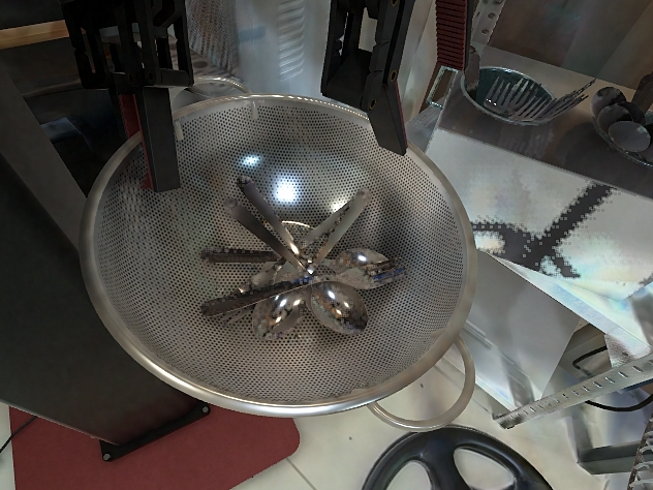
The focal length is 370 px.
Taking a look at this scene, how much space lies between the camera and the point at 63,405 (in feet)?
1.48

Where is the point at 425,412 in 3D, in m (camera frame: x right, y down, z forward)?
(0.215, 0.365, 0.778)

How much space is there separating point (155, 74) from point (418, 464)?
2.579 feet

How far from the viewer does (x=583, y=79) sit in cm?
49.7

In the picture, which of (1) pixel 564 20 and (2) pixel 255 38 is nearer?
(2) pixel 255 38

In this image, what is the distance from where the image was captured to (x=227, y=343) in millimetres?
295

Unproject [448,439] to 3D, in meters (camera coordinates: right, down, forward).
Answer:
(0.250, 0.397, 0.728)

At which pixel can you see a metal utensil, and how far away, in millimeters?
(209, 310), 300 millimeters

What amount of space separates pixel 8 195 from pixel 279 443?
0.63 meters

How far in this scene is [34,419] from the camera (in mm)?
681

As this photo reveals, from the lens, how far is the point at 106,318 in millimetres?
204

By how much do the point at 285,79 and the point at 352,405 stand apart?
1.845ft

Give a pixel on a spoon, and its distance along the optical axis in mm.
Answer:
[608, 99], 399 mm

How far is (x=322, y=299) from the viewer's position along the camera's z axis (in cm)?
32.4

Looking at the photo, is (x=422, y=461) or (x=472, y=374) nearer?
(x=472, y=374)

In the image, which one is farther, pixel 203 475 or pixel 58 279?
pixel 203 475

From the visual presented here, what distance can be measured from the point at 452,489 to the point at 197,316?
629mm

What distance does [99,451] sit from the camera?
2.169 ft

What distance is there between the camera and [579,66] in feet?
1.97
